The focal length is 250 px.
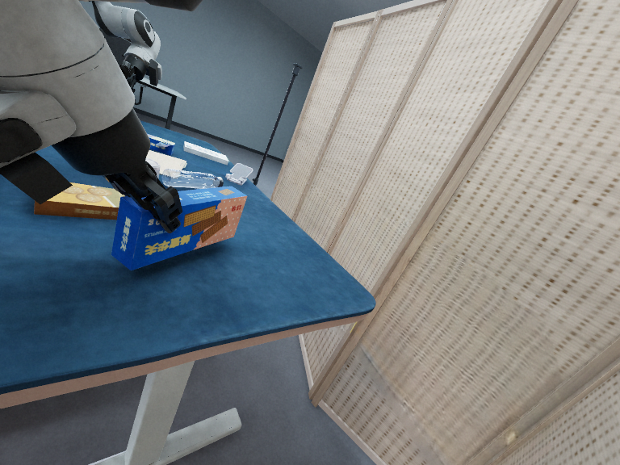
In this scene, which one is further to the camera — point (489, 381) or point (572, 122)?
point (489, 381)

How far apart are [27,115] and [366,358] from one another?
1043 mm

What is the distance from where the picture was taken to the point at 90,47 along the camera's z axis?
0.177 m

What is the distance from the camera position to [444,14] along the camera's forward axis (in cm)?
102.5

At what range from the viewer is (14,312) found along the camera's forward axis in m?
0.255

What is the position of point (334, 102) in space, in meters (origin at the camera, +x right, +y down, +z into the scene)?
(0.161, -0.850, 1.626)

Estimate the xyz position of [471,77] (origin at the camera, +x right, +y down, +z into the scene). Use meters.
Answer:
(0.523, -0.502, 0.806)

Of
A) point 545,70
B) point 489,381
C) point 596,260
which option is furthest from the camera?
point 489,381

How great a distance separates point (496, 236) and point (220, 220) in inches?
28.88

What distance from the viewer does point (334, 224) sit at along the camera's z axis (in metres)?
1.394

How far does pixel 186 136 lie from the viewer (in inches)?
54.44

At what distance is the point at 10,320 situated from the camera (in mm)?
246

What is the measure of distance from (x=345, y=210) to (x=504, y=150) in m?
0.736

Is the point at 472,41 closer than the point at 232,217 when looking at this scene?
No

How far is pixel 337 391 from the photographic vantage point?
103.1cm

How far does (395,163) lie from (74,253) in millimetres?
1037

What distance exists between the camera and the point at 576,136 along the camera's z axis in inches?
23.80
